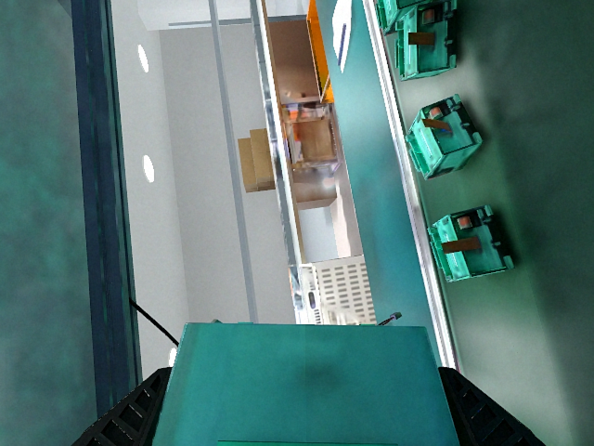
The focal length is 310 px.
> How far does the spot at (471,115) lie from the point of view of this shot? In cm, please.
35.3cm.
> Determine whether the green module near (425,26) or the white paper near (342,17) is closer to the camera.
The green module.
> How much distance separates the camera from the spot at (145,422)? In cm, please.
7.8cm.
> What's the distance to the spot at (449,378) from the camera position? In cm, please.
8.8cm.
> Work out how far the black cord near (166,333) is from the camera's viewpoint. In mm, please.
409mm.
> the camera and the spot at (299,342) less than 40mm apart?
No.
